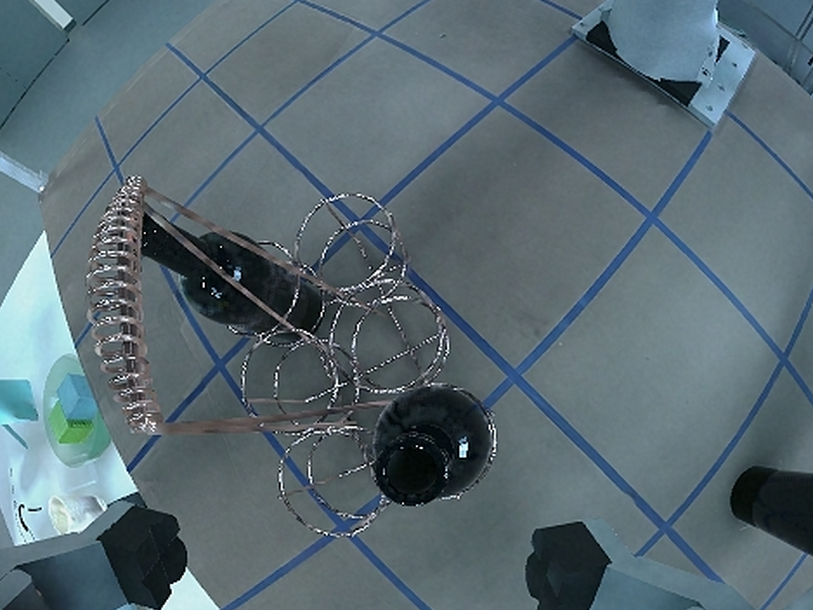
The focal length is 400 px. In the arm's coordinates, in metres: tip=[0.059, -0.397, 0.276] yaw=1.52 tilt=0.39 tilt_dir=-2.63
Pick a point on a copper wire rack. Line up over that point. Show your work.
Copper wire rack: at (132, 184)
Going straight down, the gripper lands at: (451, 429)
Offset right in the picture ≈ -0.093 m
Offset up in the picture ≈ 0.106 m
Picture right, in the arm's axes = (cos(yaw), sin(yaw)) = (cos(1.52), sin(1.52)) = (0.051, 0.999)
Picture up, in the arm's axes = (-sin(yaw), cos(yaw)) = (-0.999, 0.051)
Move = offset right × picture right + offset up × picture up = -0.093 × (0.051, 0.999) + 0.106 × (-0.999, 0.051) = (-0.111, -0.088) m
Goal = tip + move = (0.059, -0.397) + (-0.111, -0.088) = (-0.052, -0.485) m
Length of the move = √((-0.111)² + (-0.088)²) = 0.142 m
Lined up to begin with (within 0.02 m)? 0.142 ≥ 0.02, so no
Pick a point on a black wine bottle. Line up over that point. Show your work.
Black wine bottle: at (430, 451)
Going straight down, the gripper lands at: (451, 429)
Offset right in the picture ≈ 0.009 m (measured in the arm's xy plane; from this camera angle, the point appears left of the landing spot)
Offset up in the picture ≈ 0.015 m (measured in the arm's xy plane; from this camera angle, the point appears below the landing spot)
Picture right, in the arm's axes = (cos(yaw), sin(yaw)) = (cos(1.52), sin(1.52)) = (0.051, 0.999)
Picture up, in the arm's axes = (-sin(yaw), cos(yaw)) = (-0.999, 0.051)
Move = offset right × picture right + offset up × picture up = 0.009 × (0.051, 0.999) + 0.015 × (-0.999, 0.051) = (-0.015, 0.010) m
Goal = tip + move = (0.059, -0.397) + (-0.015, 0.010) = (0.044, -0.387) m
Length of the move = √((-0.015)² + 0.010²) = 0.018 m
Lined up to begin with (within 0.02 m)? 0.018 < 0.02, so yes
